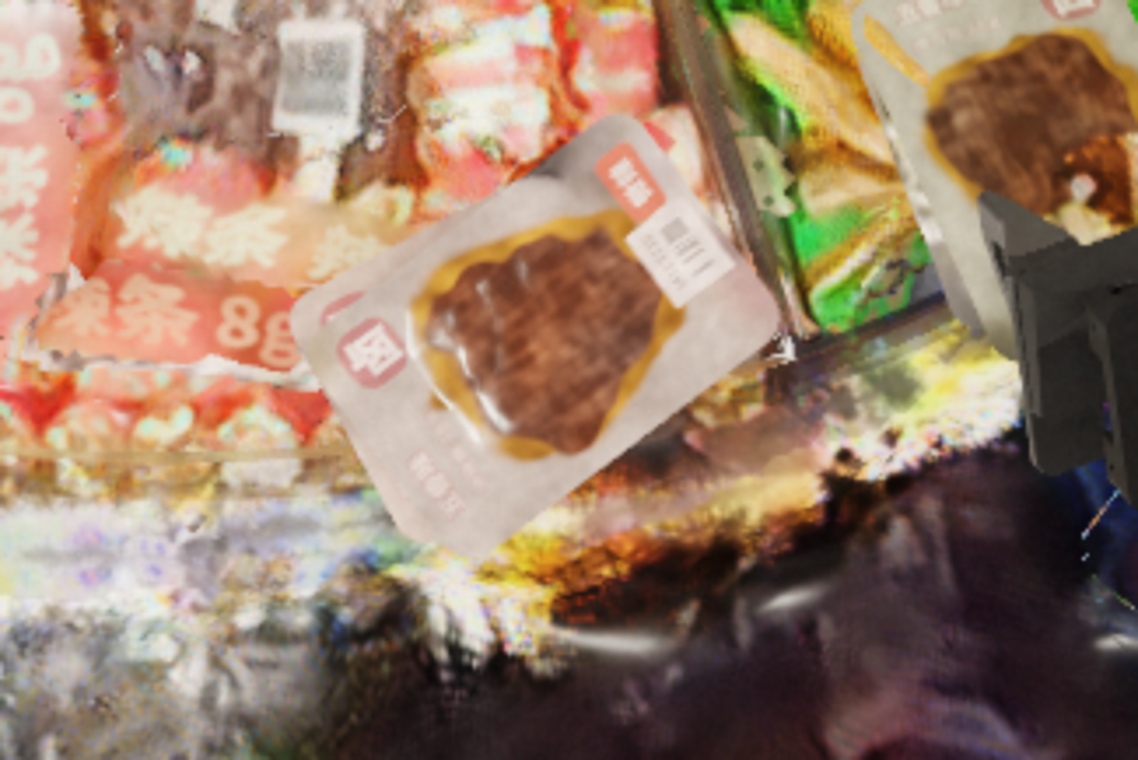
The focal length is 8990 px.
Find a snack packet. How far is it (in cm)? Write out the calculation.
Pixel: (194, 89)
Edge pixels: (125, 69), (402, 36)
Span in the image = √((402 − 125)² + (69 − 36)²) = 279 px
Actual span ≈ 7.8 cm
Depth = focal length × actual span / span in the image = 8990 × 7.8 / 279 = 251.3 cm
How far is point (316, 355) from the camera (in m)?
2.431
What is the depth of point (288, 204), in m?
2.442
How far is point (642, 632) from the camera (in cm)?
263.4
